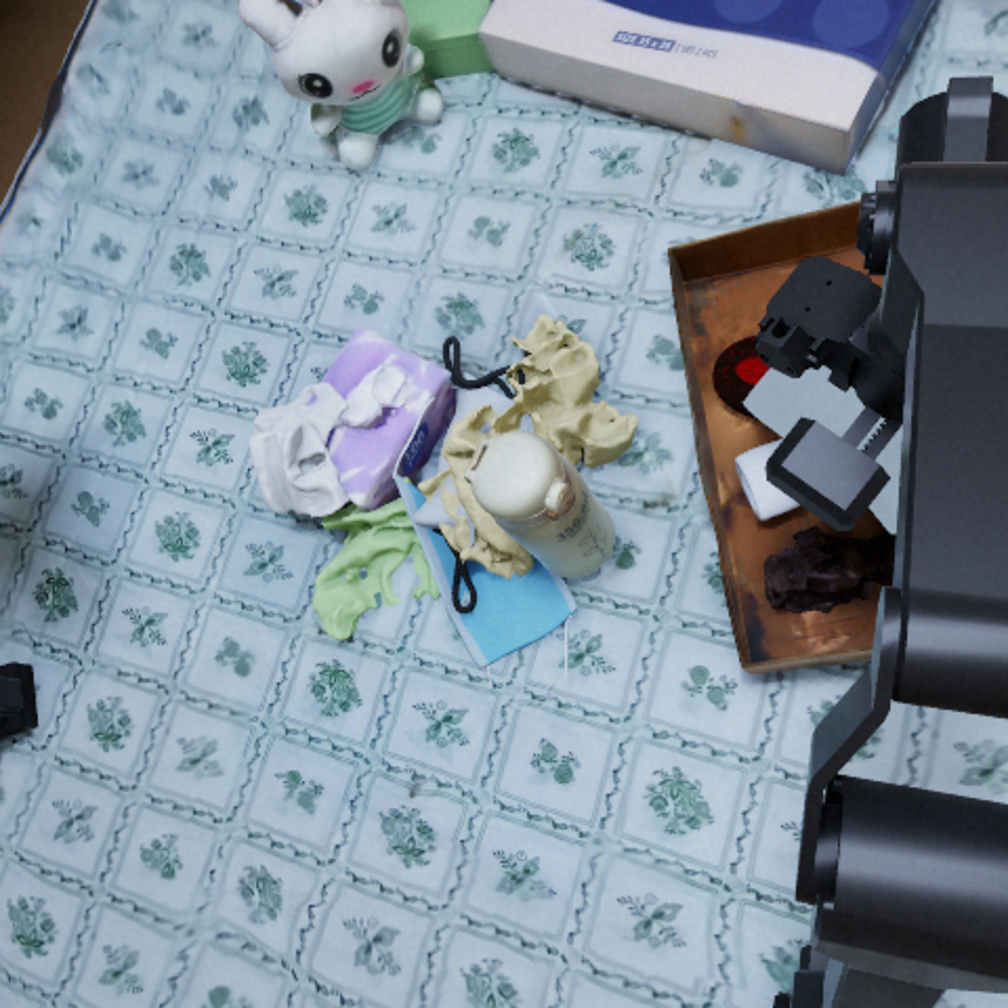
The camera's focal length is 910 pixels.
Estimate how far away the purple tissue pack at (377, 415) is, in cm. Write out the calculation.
Real size ≈ 12.3 cm
Edges: (340, 481), (413, 353)
Size in pixels = √((413 − 340)² + (481 − 353)²) = 147 px
Depth = focal length × real size / size in pixels = 910 × 12.3 / 147 = 76.1 cm
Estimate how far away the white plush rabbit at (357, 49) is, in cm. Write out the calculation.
Real size ≈ 12.3 cm
Edges: (287, 93), (406, 20)
Size in pixels = √((406 − 287)² + (93 − 20)²) = 140 px
Depth = focal length × real size / size in pixels = 910 × 12.3 / 140 = 80.0 cm
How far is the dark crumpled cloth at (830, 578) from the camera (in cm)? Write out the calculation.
Real size ≈ 5.7 cm
Edges: (830, 536), (830, 611)
Size in pixels = 611 − 536 = 75 px
Depth = focal length × real size / size in pixels = 910 × 5.7 / 75 = 69.2 cm
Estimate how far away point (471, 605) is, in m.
0.744
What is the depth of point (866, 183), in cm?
76.7
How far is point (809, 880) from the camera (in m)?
0.310
